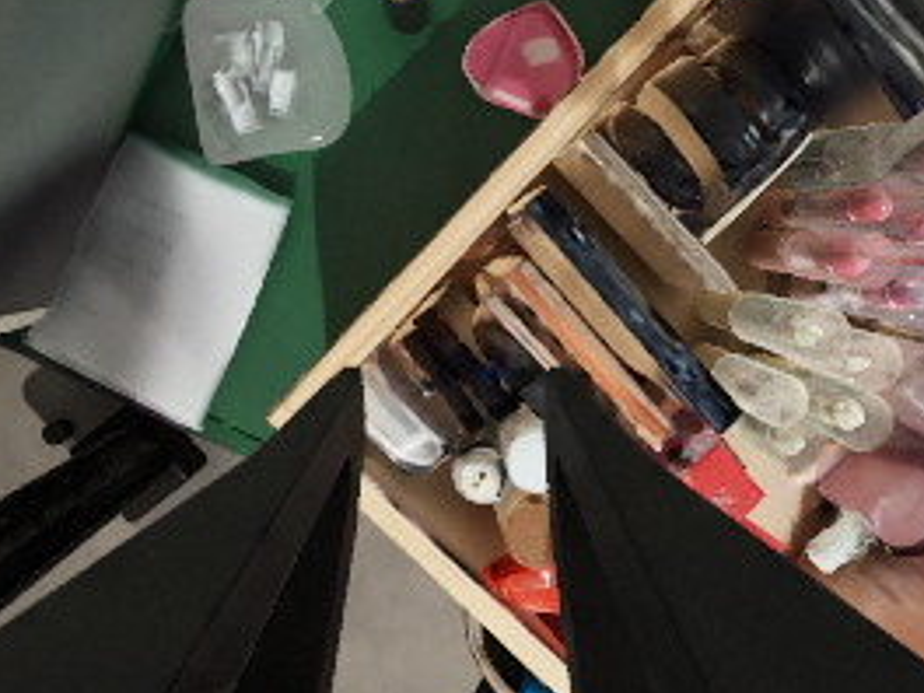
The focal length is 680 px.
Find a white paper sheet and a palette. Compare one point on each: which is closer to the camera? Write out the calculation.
White paper sheet: at (169, 274), depth ≈ 28.3 cm
Palette: at (572, 253), depth ≈ 19.4 cm
Comparison: 19.4 < 28.3
Closer to the camera: palette
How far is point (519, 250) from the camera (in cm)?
28.1
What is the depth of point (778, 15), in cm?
20.5
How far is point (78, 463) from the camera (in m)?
0.905
